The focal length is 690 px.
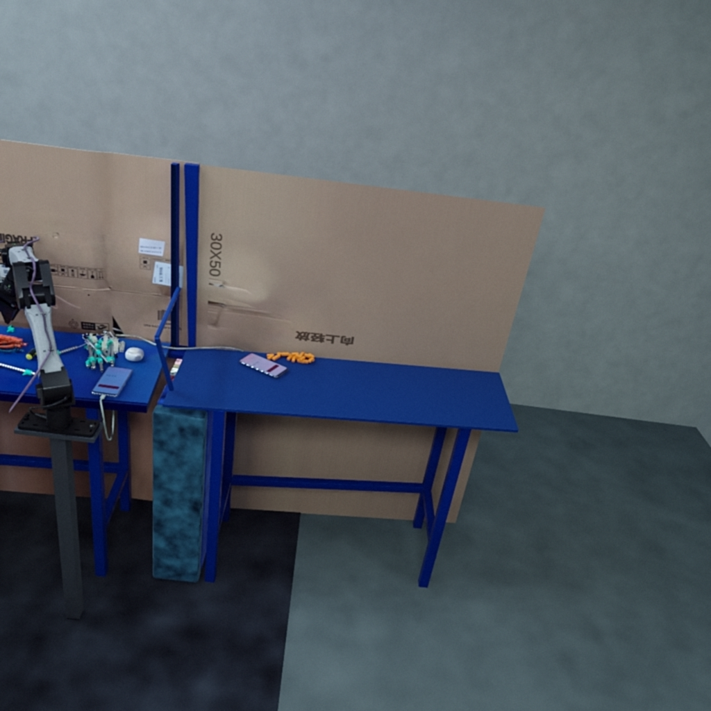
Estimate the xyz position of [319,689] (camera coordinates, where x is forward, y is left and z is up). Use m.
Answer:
(2.136, 0.111, -1.038)

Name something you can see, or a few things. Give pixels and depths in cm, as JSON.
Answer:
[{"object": "phone", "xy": [109, 385], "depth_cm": 207.0}, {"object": "tall blue block", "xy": [176, 519], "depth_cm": 226.7}]

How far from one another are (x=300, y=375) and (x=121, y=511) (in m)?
0.975

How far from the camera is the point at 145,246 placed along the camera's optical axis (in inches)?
86.89

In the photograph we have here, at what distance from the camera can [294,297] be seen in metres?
2.322

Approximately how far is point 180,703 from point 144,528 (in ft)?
2.427

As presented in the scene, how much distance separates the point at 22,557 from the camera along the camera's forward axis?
2406 mm

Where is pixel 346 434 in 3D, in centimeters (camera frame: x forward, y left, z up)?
(262.0, 3.3, -30.1)

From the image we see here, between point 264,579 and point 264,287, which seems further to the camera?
point 264,579

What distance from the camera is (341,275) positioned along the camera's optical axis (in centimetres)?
229.4

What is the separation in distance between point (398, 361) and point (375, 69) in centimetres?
134.8

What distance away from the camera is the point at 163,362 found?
2003 millimetres

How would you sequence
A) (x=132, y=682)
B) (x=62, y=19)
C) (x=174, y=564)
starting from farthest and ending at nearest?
(x=62, y=19)
(x=174, y=564)
(x=132, y=682)

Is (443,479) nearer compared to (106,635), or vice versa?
(106,635)

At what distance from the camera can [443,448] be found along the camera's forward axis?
2.684 metres

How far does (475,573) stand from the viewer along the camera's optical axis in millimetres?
2653

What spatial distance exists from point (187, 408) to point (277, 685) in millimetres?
902

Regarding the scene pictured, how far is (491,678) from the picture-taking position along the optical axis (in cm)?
225.6
